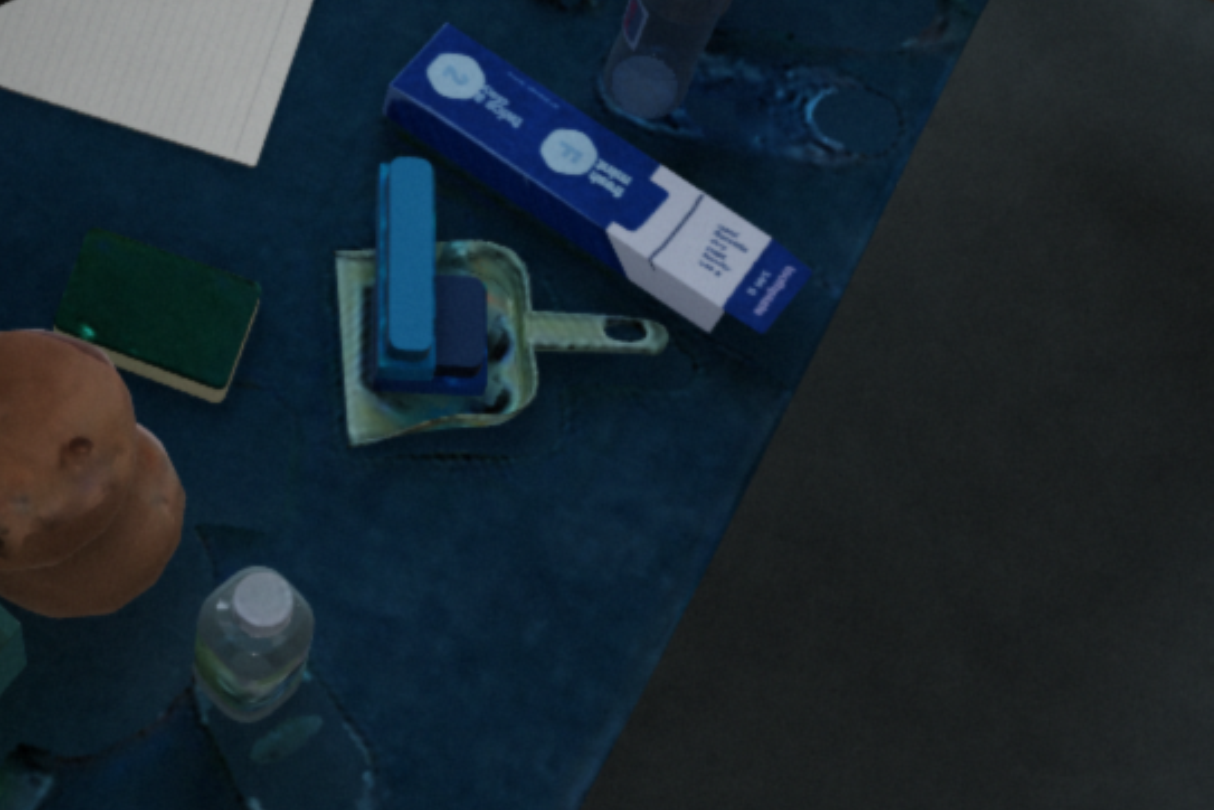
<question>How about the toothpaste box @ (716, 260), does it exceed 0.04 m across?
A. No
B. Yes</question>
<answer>B</answer>
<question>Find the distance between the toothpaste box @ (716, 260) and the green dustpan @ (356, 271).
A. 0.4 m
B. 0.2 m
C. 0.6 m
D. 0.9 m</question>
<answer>B</answer>
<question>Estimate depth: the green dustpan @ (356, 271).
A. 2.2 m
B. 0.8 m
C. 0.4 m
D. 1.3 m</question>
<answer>A</answer>
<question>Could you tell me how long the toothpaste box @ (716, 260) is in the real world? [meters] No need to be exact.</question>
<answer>0.3 m</answer>
